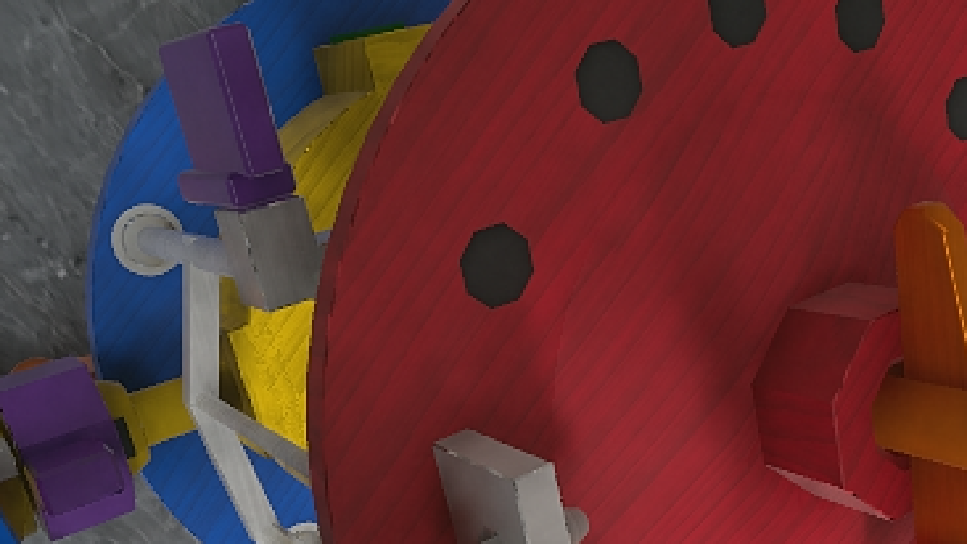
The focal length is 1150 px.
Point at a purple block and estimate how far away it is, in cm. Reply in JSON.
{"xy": [54, 400], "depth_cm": 22.8}
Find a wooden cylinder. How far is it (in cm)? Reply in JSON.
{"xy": [907, 413], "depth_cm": 16.3}
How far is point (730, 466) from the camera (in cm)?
17.7
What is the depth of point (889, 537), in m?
0.21
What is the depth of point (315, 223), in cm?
25.0
